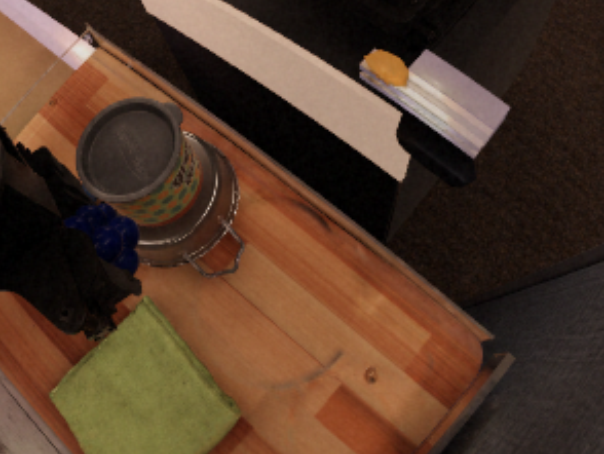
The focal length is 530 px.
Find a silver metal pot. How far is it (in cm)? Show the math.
Pixel: (171, 249)
Edge pixels: (178, 266), (227, 159)
Span in the image = √((227 − 178)² + (266 − 159)²) = 118 px
Physical span ≈ 8.2 cm
Distance from the camera = focal length × physical span ÷ span in the image = 530 × 8.2 ÷ 118 = 36.8 cm
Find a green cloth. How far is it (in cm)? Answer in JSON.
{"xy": [155, 393], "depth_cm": 32.9}
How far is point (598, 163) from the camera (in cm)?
83.8
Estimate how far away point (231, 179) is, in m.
0.358
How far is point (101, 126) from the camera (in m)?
0.297
